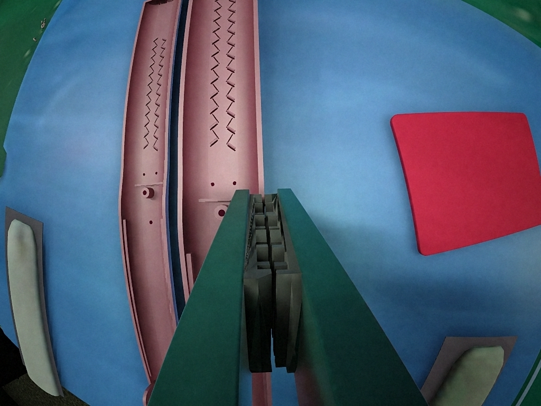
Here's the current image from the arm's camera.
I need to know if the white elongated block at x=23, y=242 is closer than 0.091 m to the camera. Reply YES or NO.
NO

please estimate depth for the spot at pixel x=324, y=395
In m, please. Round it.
~0.02 m

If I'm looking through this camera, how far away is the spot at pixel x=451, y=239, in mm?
~107 mm

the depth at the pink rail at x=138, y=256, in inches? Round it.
~5 in

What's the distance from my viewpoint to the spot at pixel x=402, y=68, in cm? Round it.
~11 cm

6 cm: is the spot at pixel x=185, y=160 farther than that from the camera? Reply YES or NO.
YES

